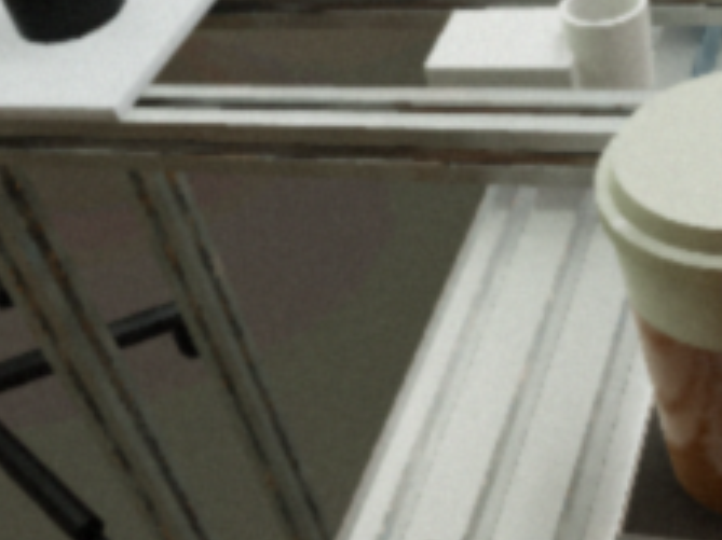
Camera distance of pixel <552, 24>? [inches] Roughly is fine.
22
Along the viewing direction, how far away is pixel <697, 98>? [inches] Roughly is fine.
13
Tell me how far into the scene pixel <713, 321> sits, measured from the camera. [inches] Roughly is fine.
13
Depth reading at pixel <710, 263>? [inches] Roughly is fine.
12
Looking at this photo, is pixel <270, 150> or pixel <700, 240> farther from where the picture was taken?
pixel <270, 150>
Depth to pixel <131, 56>, please. [inches] Roughly is fine.
24
Roughly how far is pixel <131, 56> from pixel <710, 263> in the actual scene? [inches] Roughly is fine.
15
